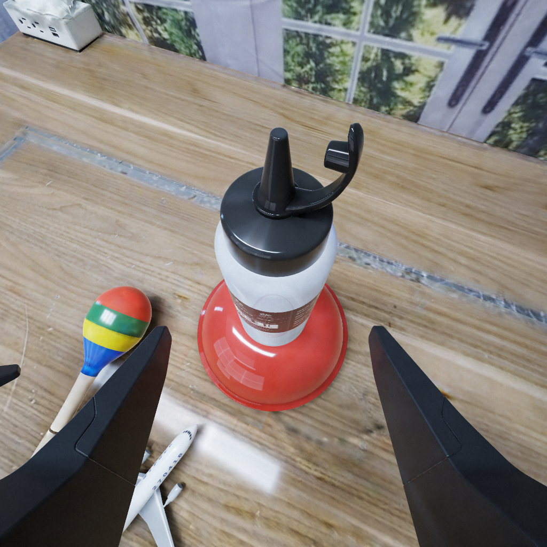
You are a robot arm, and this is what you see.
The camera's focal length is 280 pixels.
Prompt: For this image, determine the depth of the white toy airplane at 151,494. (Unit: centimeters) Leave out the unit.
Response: 24.1

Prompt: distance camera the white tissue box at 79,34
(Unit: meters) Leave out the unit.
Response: 0.506

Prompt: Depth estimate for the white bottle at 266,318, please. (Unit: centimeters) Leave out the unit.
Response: 16.2

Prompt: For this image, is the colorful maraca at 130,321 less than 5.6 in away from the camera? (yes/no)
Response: No

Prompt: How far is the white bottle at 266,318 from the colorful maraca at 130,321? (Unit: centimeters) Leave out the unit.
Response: 17.4

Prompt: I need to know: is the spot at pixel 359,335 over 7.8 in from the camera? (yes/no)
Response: Yes

